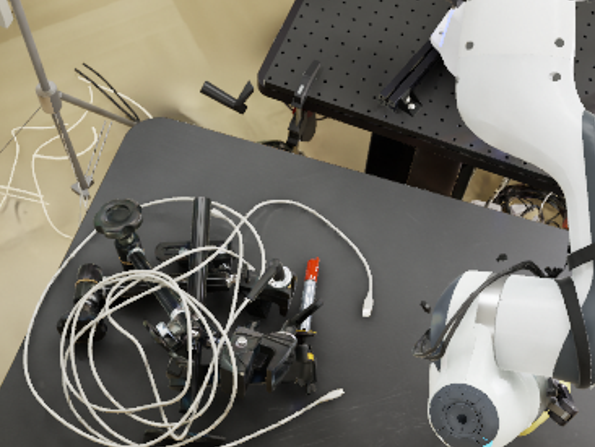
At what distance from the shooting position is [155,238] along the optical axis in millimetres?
1411

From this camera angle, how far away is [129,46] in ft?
8.278

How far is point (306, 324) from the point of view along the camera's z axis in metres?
1.328

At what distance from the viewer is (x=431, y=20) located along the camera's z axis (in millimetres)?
1639

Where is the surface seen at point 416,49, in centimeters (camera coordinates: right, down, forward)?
(20.9, -30.6, 160.5)

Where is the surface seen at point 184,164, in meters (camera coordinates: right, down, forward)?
(-0.188, -0.097, 1.480)

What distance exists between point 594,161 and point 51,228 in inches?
64.92

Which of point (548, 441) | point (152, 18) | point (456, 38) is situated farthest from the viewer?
point (152, 18)

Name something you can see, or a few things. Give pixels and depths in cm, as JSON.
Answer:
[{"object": "black mounting equipment", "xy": [277, 277], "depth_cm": 125.2}]

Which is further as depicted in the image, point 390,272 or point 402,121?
point 402,121

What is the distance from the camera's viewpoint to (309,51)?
1.591 metres

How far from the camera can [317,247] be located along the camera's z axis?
4.633ft

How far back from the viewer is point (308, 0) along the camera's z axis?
164.8 centimetres

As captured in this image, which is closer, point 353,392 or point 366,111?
point 353,392

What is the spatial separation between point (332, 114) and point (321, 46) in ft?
0.433

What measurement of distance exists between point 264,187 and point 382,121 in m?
0.237

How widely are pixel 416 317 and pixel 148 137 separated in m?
0.540

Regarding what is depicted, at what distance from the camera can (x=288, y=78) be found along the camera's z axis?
5.117ft
